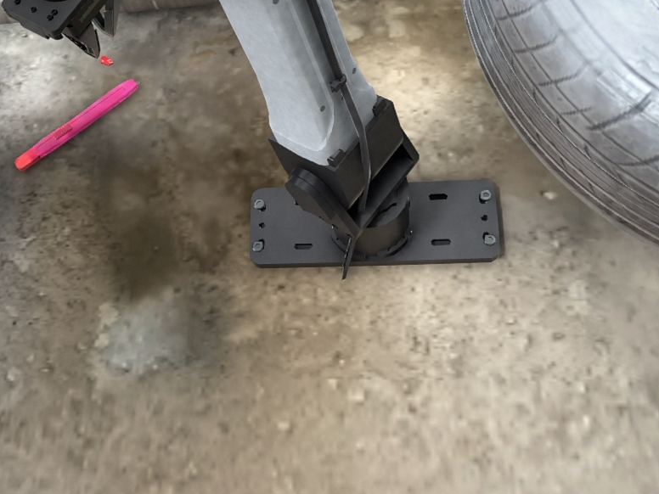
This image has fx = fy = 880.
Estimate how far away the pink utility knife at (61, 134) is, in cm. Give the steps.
Actual size ≈ 13.9 cm
Edges: (17, 166), (137, 81)
Size in the image = √((137 − 17)² + (166 − 81)²) = 147 px
Distance from the camera = focal length × actual size ÷ size in the image = 880 × 13.9 ÷ 147 = 83.2 cm
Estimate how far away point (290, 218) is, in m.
0.734
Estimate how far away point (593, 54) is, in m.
0.563
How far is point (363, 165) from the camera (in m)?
0.605
